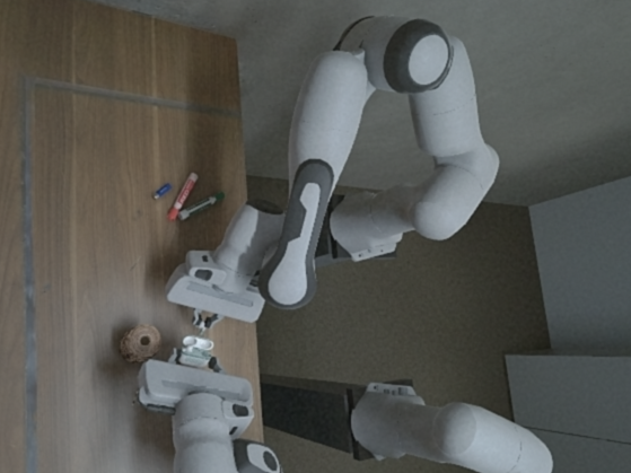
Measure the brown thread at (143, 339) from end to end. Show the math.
Physical size ~ 8.6 cm
Opposite edges: (125, 358), (155, 328)
Size in the image = sqrt((155 - 125)**2 + (358 - 328)**2) = 42 px
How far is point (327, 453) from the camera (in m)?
2.09
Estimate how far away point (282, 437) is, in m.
2.00
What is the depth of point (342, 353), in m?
2.22
